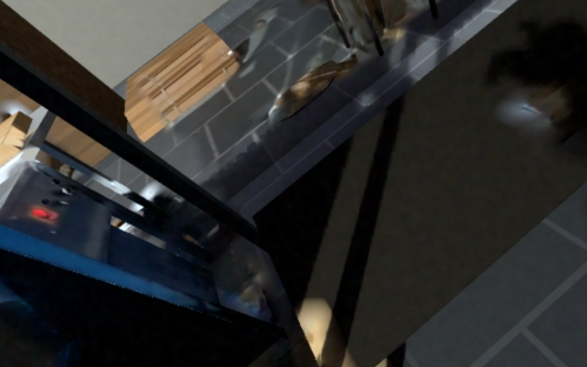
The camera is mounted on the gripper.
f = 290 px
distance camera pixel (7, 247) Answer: around 54.2 centimetres
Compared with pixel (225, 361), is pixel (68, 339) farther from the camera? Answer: no
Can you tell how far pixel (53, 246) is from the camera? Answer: around 60.5 centimetres
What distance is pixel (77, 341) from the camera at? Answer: around 70.7 centimetres
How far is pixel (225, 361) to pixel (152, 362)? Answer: around 22.9 centimetres
